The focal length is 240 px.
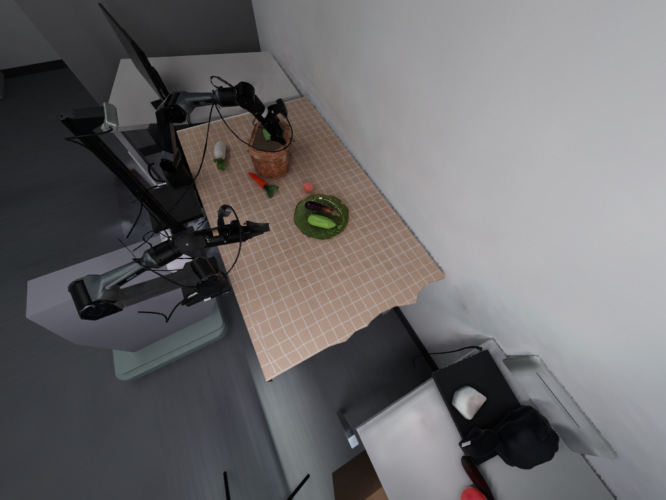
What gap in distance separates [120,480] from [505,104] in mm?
2222

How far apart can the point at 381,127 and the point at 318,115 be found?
0.606 meters

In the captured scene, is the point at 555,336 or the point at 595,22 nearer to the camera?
the point at 595,22

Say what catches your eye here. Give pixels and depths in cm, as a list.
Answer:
- black cap [529, 439]: 66.5 cm
- screen [144, 63]: 115.9 cm

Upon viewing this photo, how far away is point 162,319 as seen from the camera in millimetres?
1267

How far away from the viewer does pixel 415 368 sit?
1.534m

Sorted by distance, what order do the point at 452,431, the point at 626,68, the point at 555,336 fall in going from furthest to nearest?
the point at 452,431 → the point at 555,336 → the point at 626,68

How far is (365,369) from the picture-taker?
4.987ft

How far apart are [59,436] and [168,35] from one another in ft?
8.417

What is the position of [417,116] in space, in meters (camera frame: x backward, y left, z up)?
(-0.833, -0.290, 0.457)

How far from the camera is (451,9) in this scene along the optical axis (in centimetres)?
60.3

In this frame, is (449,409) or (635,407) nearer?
(635,407)

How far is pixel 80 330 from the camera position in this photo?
40.97 inches

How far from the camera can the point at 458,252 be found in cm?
92.2

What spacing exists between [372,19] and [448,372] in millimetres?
1249

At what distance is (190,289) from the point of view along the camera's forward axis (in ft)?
3.077

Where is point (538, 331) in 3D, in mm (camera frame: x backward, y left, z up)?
(-749, -632, -249)

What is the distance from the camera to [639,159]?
43.0cm
